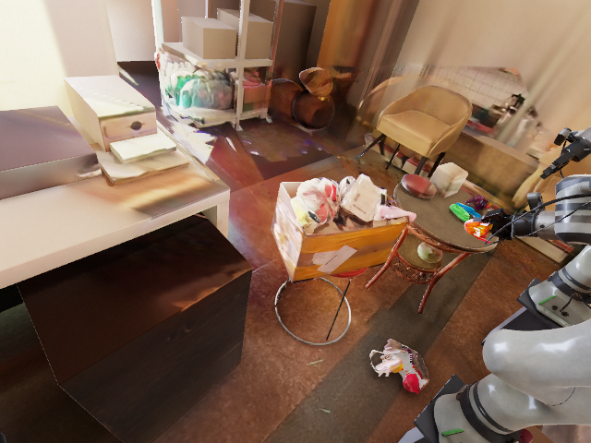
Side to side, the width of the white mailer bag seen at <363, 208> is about 11 cm.
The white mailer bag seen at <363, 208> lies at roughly 100 cm from the camera.
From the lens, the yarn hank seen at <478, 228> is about 100 cm away.
